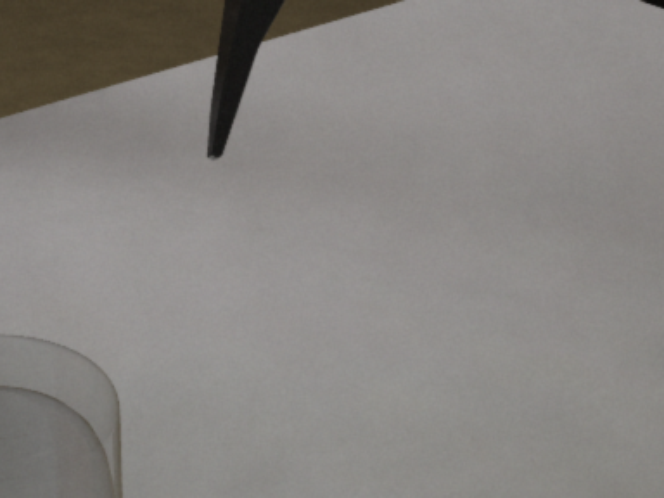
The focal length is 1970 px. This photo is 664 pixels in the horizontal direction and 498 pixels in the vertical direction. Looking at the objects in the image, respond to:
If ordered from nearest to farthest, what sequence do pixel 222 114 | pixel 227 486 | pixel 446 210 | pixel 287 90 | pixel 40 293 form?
pixel 222 114 < pixel 227 486 < pixel 40 293 < pixel 446 210 < pixel 287 90

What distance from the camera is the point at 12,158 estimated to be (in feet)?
2.626

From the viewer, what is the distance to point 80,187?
2.557ft

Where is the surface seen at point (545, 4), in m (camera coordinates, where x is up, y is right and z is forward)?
(0.126, 0.110, 1.012)

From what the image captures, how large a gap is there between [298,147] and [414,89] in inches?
3.55

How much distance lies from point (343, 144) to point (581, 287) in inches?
5.86

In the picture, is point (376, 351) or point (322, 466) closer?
point (322, 466)

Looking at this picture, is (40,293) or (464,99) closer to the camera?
(40,293)

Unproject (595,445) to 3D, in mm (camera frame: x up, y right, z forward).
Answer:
(-63, 85, 631)

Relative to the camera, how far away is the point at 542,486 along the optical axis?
0.608 meters

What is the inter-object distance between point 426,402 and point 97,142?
23.3 centimetres

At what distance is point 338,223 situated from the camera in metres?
0.765

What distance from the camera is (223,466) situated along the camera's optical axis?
0.607 m

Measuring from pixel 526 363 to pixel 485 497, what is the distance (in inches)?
3.38

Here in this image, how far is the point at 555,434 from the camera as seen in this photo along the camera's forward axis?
63.6 cm

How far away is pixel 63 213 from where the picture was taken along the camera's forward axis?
2.486 ft

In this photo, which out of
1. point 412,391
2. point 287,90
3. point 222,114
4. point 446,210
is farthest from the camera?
point 287,90

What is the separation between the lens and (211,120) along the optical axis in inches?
21.32

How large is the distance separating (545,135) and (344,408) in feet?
0.832

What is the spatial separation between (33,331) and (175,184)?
13.2cm

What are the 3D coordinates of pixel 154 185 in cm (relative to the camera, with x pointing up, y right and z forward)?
(2.5, -7.0, 78.5)

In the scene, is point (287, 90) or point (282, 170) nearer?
point (282, 170)

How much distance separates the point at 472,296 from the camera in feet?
2.355
